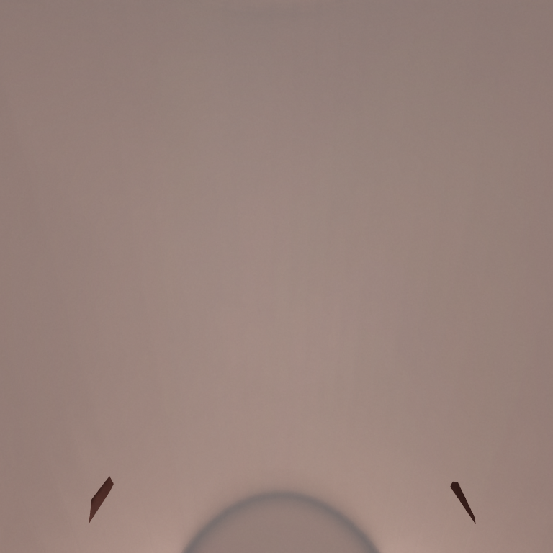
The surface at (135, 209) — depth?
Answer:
around 4.7 cm
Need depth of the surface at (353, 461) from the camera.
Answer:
around 7.7 cm
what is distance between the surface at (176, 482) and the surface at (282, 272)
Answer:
around 6.5 cm
